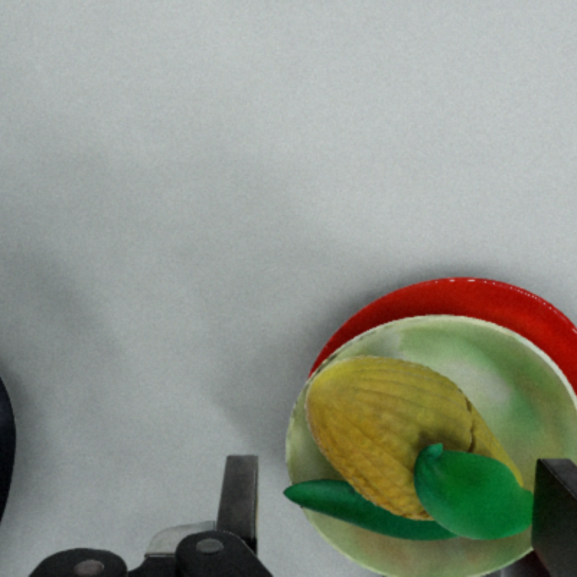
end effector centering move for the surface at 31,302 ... 11 cm to the left and 3 cm up
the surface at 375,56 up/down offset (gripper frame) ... 10 cm up
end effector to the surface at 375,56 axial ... 7 cm
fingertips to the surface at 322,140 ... 11 cm
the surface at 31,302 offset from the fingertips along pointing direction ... 8 cm
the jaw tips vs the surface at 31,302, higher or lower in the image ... lower
